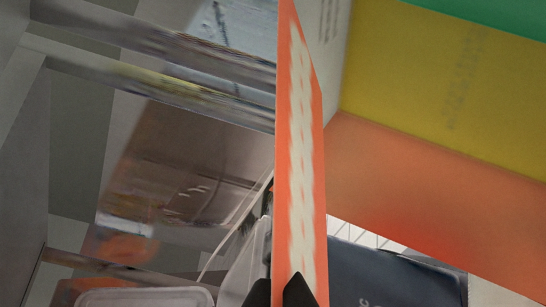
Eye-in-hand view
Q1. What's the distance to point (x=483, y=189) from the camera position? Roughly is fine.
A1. Approximately 22 centimeters

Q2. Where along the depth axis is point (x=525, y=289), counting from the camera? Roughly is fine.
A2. Approximately 20 centimeters

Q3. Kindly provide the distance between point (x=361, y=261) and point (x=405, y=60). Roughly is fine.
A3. Approximately 64 centimeters

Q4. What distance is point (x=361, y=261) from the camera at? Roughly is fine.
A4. Approximately 82 centimeters

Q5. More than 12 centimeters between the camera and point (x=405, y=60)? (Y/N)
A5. Y

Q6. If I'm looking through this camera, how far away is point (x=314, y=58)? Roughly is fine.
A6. Approximately 20 centimeters

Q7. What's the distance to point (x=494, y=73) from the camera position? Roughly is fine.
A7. Approximately 20 centimeters

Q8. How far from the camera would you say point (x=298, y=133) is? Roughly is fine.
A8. Approximately 13 centimeters

